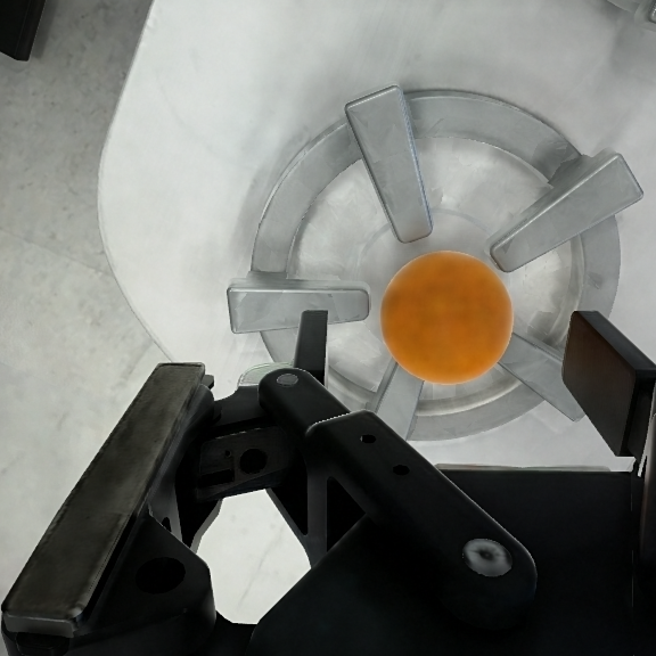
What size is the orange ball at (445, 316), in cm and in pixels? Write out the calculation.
Actual size ~ 4.1 cm
Opposite edges: (399, 271), (494, 365)
Apparent size = sqrt((494 - 399)**2 + (365 - 271)**2) = 134 px
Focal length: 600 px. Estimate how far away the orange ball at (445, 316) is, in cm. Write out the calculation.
Depth = focal length * actual size / apparent size = 600 * 4.1 / 134 = 18.4 cm
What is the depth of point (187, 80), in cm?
19.8
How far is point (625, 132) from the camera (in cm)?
20.2
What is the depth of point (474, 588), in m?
0.069
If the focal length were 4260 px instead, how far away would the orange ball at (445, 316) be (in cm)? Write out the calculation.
Depth = focal length * actual size / apparent size = 4260 * 4.1 / 134 = 130.3 cm
